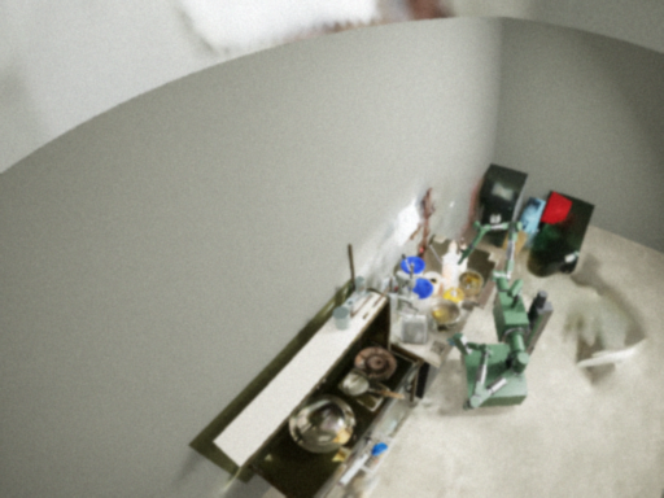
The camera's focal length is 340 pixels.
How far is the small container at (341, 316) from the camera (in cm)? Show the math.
Physical span: about 12.9 cm
Opposite edges: (340, 306), (343, 330)
Span in the image = sqrt((343 - 340)^2 + (330 - 306)^2) = 24 px
Distance = focal length * physical span / span in the image = 340 * 12.9 / 24 = 182.8 cm
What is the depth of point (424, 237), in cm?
281.7
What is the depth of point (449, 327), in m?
2.196
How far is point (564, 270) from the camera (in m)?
3.300
